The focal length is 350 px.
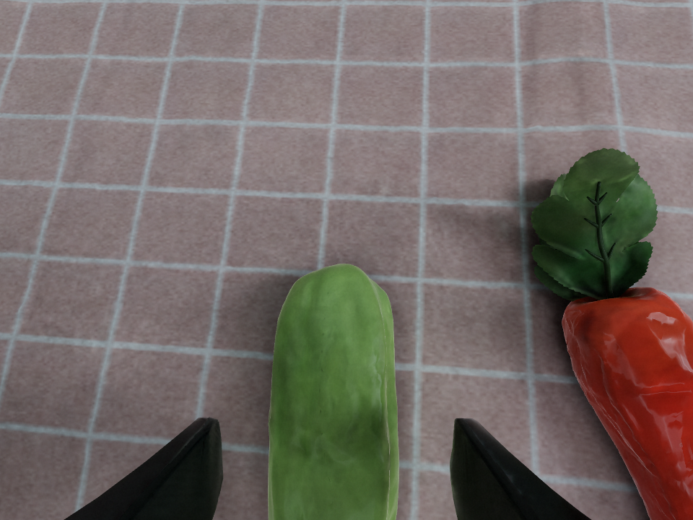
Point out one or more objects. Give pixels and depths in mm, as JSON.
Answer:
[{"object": "light green cucumber", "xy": [344, 424], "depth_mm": 110}]

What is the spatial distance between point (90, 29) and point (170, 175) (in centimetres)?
11.0

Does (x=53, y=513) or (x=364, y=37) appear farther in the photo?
(x=364, y=37)

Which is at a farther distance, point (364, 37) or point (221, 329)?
point (364, 37)

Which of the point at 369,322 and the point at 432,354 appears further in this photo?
the point at 432,354

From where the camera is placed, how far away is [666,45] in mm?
181

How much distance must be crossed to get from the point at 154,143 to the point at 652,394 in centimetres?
24.2

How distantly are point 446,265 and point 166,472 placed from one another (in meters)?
0.130

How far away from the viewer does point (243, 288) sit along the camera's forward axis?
0.553 feet

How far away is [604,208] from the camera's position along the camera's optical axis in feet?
0.414

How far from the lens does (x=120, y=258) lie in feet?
0.578

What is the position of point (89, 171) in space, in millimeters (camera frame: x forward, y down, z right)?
(188, -46, -135)

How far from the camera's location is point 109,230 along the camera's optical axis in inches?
7.07

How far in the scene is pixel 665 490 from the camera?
0.388ft

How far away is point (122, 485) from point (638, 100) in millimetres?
250

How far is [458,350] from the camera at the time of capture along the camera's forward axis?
15.6 centimetres

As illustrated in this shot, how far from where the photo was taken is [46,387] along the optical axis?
0.165m

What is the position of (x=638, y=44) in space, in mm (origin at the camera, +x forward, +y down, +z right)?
(181, -112, 152)
